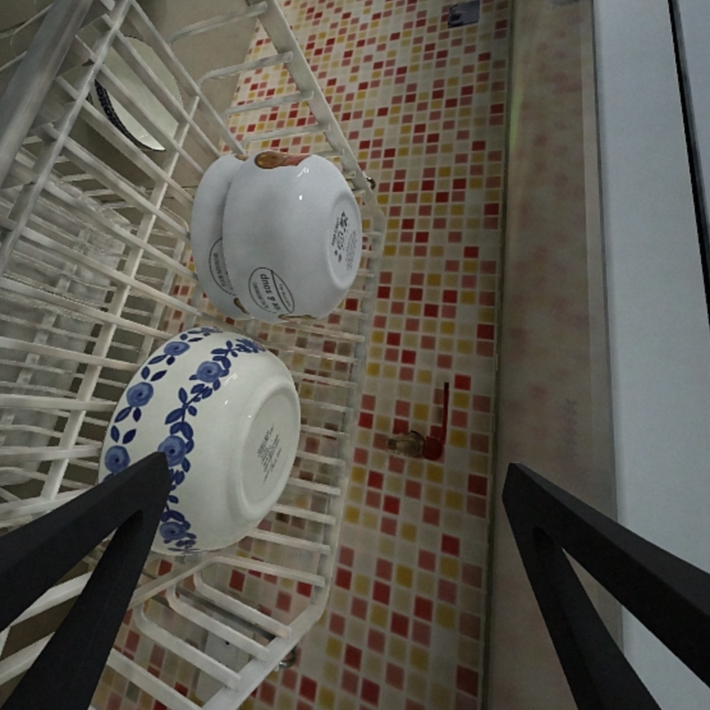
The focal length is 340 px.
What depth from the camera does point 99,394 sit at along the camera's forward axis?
0.527 metres

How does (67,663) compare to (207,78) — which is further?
(207,78)

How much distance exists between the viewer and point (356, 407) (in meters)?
0.354

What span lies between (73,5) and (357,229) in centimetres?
21.4

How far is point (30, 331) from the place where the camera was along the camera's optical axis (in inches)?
15.58

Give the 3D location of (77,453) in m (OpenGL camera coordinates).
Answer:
(-0.149, -0.049, -0.173)

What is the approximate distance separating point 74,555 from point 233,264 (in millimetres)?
182

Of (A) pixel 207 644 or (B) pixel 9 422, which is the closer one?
(B) pixel 9 422

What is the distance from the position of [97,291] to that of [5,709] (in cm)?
53.7

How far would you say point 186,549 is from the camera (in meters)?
0.207

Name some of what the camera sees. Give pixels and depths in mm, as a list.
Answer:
- red handled wall tap (406, 444): 438 mm
- white bowl (317, 232): 214 mm

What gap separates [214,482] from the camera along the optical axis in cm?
19.0

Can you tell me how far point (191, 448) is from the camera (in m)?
0.183

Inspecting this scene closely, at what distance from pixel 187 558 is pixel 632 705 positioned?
0.995 feet

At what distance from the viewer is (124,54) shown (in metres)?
0.151

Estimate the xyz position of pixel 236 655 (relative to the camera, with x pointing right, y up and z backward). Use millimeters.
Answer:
(-168, -382, -501)

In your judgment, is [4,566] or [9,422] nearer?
[4,566]

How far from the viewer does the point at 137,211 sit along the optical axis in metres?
0.522
